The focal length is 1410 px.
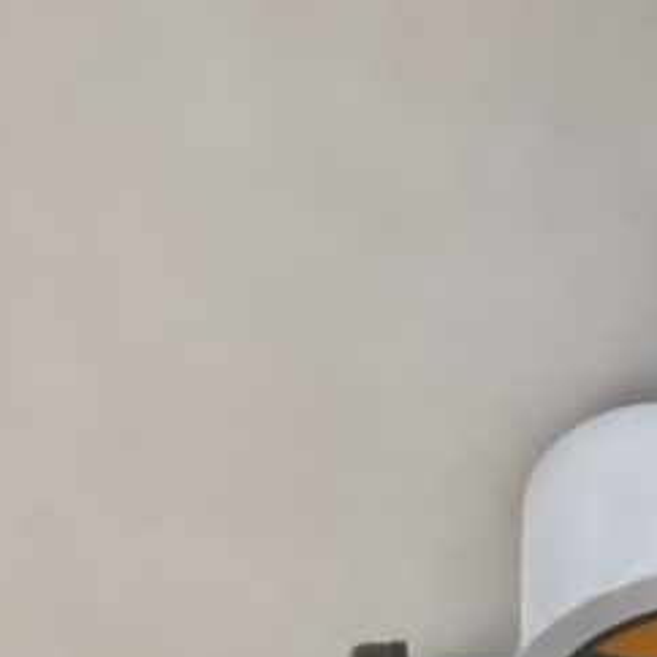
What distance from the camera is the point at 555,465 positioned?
19.4cm

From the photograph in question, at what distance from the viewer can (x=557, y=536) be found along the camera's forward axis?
7.06 inches

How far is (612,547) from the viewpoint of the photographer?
0.168m

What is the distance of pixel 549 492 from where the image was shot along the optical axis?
0.190m

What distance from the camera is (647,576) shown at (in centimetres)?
15.4
